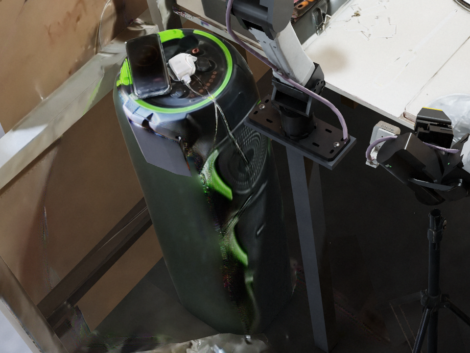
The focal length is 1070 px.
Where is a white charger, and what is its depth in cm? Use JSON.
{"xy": [187, 69], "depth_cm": 211.4}
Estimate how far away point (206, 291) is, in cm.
255.5
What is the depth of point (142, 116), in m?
2.081
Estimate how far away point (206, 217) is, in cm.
228.5
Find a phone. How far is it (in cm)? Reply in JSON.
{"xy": [146, 84], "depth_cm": 210.2}
